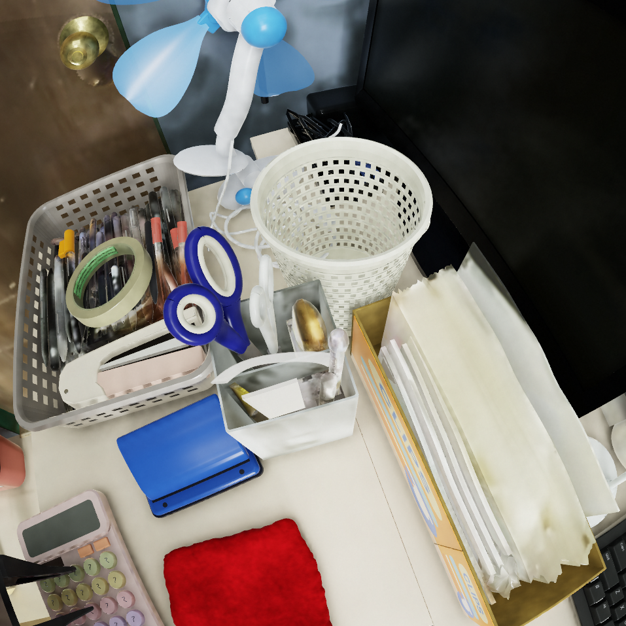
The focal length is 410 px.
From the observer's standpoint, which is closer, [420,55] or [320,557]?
[320,557]

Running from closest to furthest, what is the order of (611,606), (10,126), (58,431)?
(611,606) < (58,431) < (10,126)

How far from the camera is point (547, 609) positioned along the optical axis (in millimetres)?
199

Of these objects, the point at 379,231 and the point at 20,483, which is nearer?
the point at 379,231

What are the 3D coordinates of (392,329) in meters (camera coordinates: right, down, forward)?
(0.067, 0.014, 0.339)

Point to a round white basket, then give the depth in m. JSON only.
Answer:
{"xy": [364, 273], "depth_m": 0.280}

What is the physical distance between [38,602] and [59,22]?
146.4 centimetres

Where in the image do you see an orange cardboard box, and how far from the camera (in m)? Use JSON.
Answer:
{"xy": [369, 367], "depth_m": 0.326}

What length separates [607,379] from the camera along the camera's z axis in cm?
24.0

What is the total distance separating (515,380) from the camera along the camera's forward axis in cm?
26.2

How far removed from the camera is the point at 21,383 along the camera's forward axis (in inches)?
12.89

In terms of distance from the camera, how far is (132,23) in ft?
1.175

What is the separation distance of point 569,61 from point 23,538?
62.0cm

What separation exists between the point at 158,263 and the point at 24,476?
118.6 centimetres

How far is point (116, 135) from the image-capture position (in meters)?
0.523

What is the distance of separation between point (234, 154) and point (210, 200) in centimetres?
9.1

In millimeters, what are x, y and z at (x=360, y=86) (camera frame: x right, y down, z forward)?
(60, -289, 462)

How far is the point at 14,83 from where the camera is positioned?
380 mm

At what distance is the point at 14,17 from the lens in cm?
30.8

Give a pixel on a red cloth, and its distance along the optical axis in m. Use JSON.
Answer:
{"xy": [271, 620], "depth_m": 0.270}
